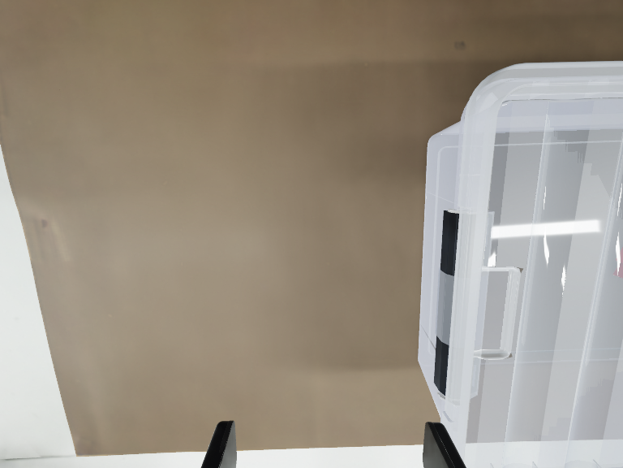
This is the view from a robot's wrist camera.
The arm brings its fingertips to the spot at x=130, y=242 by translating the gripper 10.3 in to the left, 0.3 in up and 12.0 in forward.
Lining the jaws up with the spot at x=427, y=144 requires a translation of 5.7 in to the right and 5.6 in up.
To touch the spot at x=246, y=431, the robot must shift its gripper 4.5 in to the left, 12.1 in down and 12.1 in forward.
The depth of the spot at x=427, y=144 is 15.7 in.
